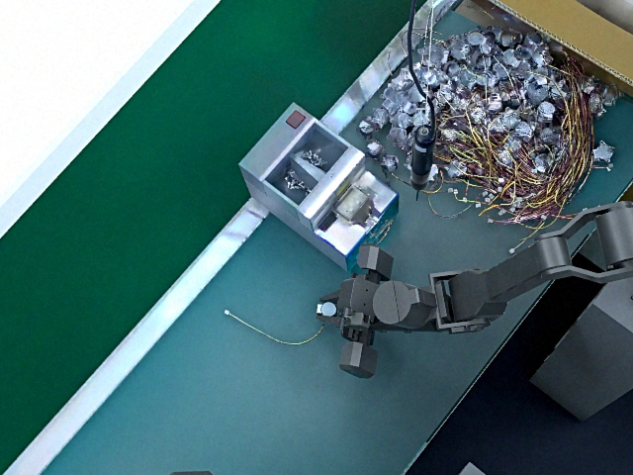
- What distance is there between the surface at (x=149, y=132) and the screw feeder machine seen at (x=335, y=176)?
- Approximately 0.37m.
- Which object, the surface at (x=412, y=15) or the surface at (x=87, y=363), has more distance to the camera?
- The surface at (x=87, y=363).
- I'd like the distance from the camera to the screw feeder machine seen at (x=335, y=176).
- Approximately 1.43m.
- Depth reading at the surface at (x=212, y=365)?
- Approximately 1.52m.
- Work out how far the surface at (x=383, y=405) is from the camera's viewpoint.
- Approximately 1.49m.
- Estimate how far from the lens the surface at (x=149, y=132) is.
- Approximately 1.64m.
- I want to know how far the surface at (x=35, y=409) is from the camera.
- Approximately 1.52m.
